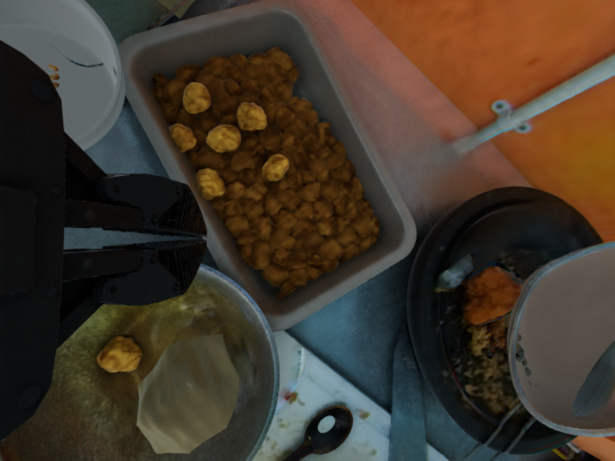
1. To center the gripper's aim on the large knife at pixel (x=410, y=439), which vertical direction in the camera picture?
down
2. The gripper should point straight at the beige wavy sheet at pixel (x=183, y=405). How far must it move in each in-plane direction?
21 mm to the left and 127 mm down
3. Robot: what's my move to the spot at pixel (x=474, y=126) in my own frame, on all axes?
297 mm to the right, 161 mm up and 229 mm forward
4. From fingertips to the spot at pixel (x=464, y=240), what's the distance?
291 mm
5. Relative to the gripper, how far over to the left or right is the large knife?
181 mm to the right
6. The large knife — how far ahead of the fingertips along the approach axis?
149 mm
7. distance left right from fingers to the spot at pixel (x=183, y=111)?
61 mm to the left
